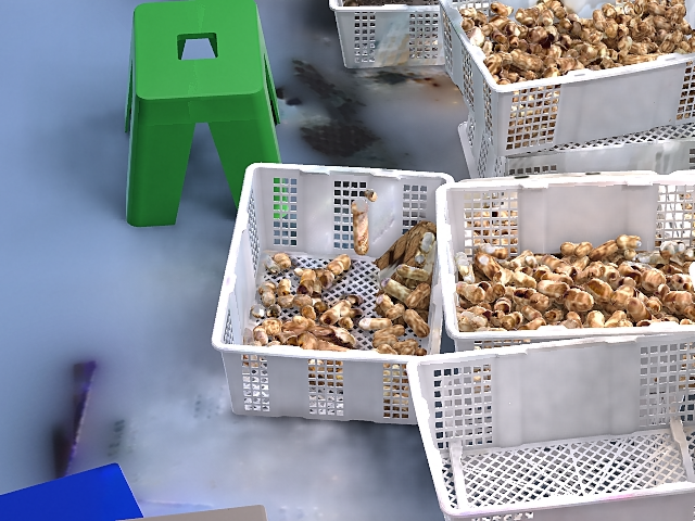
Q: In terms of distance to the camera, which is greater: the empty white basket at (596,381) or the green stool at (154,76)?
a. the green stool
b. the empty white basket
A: a
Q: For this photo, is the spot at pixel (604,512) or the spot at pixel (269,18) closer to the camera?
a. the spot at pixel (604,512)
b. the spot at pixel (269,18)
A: a
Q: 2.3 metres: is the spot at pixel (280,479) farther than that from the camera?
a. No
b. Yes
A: b
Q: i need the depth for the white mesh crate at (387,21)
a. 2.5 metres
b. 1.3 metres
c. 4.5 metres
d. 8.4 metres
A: c
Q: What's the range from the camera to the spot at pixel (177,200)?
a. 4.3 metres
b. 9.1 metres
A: a
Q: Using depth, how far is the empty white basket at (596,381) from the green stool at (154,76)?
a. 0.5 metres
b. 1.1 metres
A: b
